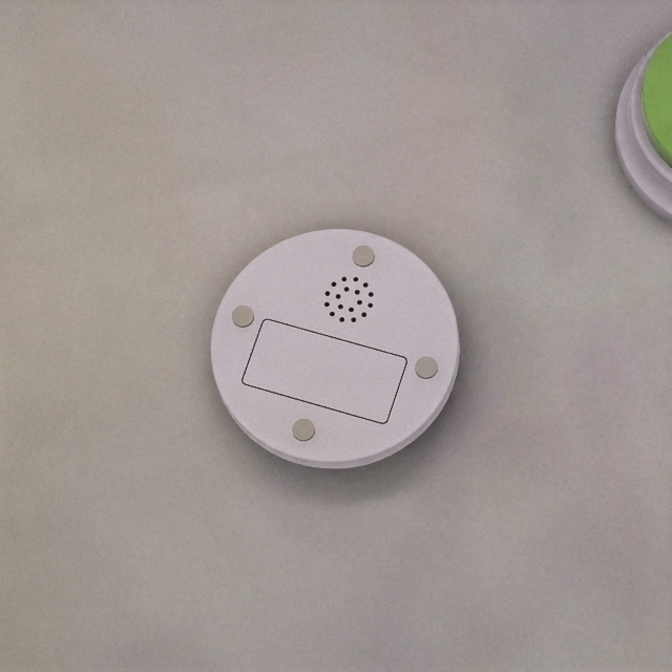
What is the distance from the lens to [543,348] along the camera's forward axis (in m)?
0.838

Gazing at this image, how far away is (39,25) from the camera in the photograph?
2.959 ft

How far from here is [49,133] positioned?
885mm

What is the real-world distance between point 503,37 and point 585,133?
2.06 inches

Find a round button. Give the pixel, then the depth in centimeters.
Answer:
(296, 354), 79.8 centimeters

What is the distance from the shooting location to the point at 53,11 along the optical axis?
0.904m

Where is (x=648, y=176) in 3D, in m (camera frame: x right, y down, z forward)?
(0.116, -0.059, 0.843)

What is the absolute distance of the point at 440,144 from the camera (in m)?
0.870

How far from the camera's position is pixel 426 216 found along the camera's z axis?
2.821ft

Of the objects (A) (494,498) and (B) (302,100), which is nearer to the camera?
(A) (494,498)

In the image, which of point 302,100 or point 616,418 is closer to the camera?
point 616,418

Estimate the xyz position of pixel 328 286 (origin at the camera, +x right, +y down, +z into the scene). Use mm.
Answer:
(-3, -18, 806)

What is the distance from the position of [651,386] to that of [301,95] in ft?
0.586

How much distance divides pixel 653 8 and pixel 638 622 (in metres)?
0.244

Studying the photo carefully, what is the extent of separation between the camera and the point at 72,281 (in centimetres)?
86.2

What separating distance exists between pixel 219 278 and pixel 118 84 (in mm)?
93

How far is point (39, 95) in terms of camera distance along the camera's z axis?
0.891 meters
